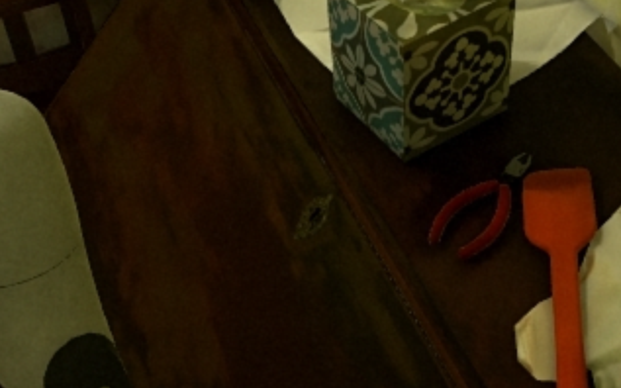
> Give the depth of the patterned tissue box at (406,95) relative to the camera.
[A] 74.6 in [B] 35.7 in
B
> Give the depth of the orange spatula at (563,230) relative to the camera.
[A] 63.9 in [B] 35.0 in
B
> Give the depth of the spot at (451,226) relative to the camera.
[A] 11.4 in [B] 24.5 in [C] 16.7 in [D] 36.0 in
D
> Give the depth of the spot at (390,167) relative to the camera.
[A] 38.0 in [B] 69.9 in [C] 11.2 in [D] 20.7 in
A
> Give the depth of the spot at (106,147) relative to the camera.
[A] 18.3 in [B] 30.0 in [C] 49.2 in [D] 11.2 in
C
